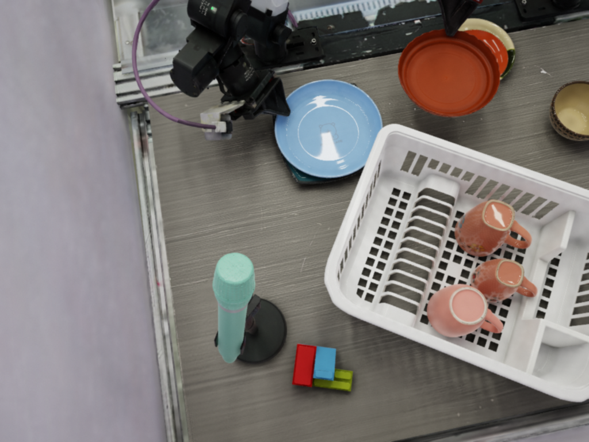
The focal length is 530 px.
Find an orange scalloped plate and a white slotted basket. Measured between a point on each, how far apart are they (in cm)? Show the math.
Orange scalloped plate: pixel (433, 56), depth ≈ 94.5 cm
White slotted basket: pixel (540, 364), depth ≈ 87.5 cm
Difference in the image plane ≈ 55.3 cm
Depth difference = 94.5 − 87.5 = 7.0 cm
Distance = √(difference in the image plane² + depth difference²) = √(55.3² + 7.0²) = 55.7 cm
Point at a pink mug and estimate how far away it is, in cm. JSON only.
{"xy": [492, 281], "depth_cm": 83.6}
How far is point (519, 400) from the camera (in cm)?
86.9
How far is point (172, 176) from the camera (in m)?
0.995
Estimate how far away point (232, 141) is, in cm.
101.4
